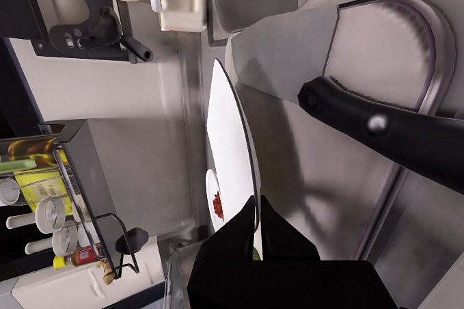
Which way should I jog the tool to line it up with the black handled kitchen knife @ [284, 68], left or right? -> right
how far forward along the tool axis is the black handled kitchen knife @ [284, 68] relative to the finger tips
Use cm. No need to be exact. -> about 5 cm
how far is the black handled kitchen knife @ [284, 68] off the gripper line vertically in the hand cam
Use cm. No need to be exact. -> up by 10 cm
